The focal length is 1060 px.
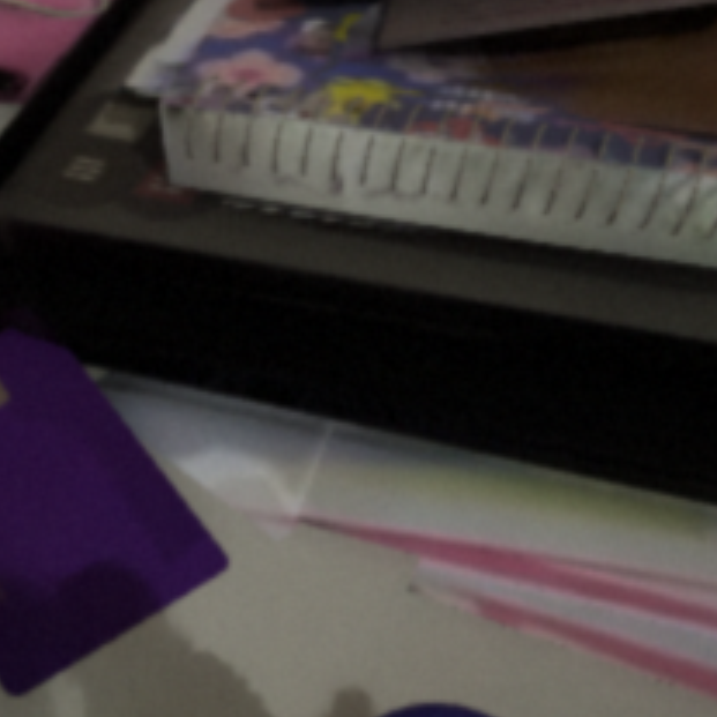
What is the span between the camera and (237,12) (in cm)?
29.7

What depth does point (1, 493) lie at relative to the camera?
0.235 metres

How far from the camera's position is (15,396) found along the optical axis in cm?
25.1

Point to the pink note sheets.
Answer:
(656,614)

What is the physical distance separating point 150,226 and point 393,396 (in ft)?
0.257

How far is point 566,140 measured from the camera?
25.5 cm

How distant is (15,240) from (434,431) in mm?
123

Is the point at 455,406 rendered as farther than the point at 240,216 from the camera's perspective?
No

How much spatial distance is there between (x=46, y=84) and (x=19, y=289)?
0.304 ft

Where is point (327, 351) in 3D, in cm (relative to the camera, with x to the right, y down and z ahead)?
(-0.8, -0.2, 26.0)

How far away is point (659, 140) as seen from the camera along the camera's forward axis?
25.6cm

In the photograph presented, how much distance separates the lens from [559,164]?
0.817 feet

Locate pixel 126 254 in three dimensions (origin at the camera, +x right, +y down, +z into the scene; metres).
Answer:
(-0.060, -0.027, 0.273)

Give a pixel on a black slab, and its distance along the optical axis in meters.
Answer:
(611,431), 0.244 meters

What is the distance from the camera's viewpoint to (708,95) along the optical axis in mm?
256

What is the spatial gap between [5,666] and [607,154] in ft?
0.572

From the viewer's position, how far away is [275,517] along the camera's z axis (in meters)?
0.239

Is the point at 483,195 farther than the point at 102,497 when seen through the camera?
Yes
